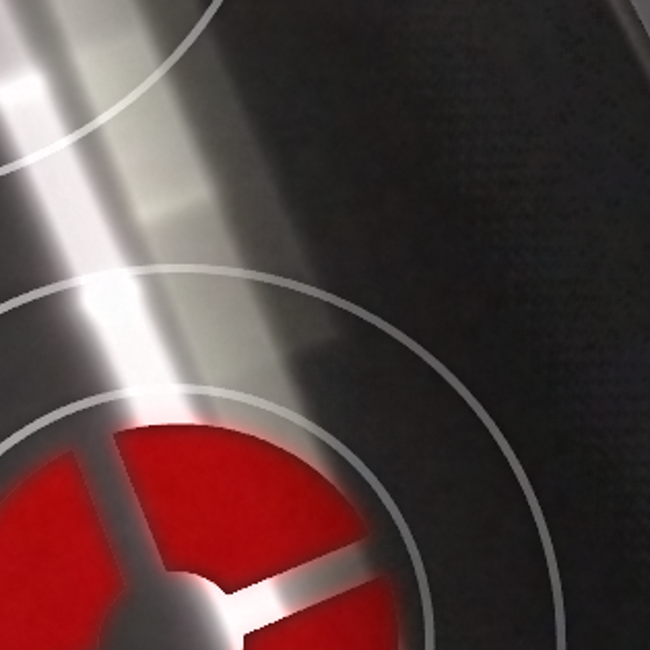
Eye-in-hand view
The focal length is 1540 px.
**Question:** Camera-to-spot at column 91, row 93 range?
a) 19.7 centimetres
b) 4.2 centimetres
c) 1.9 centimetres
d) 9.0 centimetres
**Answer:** a)

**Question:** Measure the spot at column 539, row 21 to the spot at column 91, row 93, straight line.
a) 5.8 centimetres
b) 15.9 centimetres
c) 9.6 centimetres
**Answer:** a)

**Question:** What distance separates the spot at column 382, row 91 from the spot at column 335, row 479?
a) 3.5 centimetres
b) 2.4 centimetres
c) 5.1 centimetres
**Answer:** c)

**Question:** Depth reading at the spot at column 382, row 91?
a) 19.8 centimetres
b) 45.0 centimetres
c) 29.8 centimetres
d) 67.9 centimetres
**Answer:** a)

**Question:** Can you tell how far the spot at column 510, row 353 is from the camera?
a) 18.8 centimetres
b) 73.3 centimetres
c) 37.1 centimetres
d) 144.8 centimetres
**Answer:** a)

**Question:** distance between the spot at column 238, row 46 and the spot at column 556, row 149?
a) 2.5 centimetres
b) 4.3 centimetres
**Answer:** b)

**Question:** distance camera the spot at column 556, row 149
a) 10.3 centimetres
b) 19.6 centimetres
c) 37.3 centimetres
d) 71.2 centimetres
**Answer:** b)

